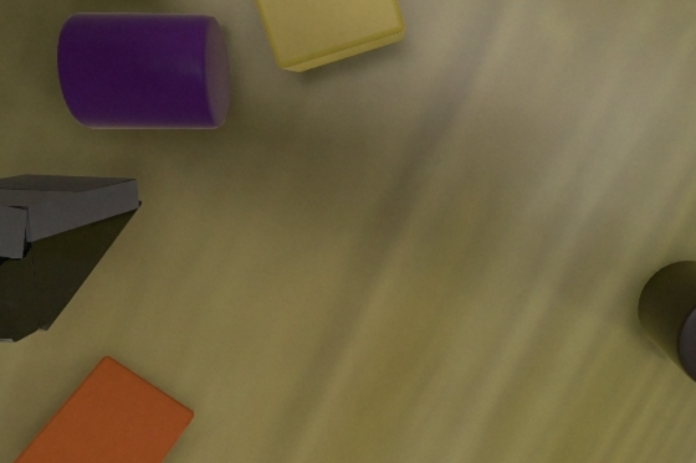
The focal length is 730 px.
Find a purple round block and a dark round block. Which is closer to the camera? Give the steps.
Purple round block: pixel (188, 66), depth ≈ 16.9 cm
Dark round block: pixel (681, 296), depth ≈ 19.2 cm
Depths: 16.9 < 19.2
Answer: purple round block
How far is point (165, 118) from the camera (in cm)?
17.6
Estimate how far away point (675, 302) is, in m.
0.192
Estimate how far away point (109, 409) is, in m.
0.204
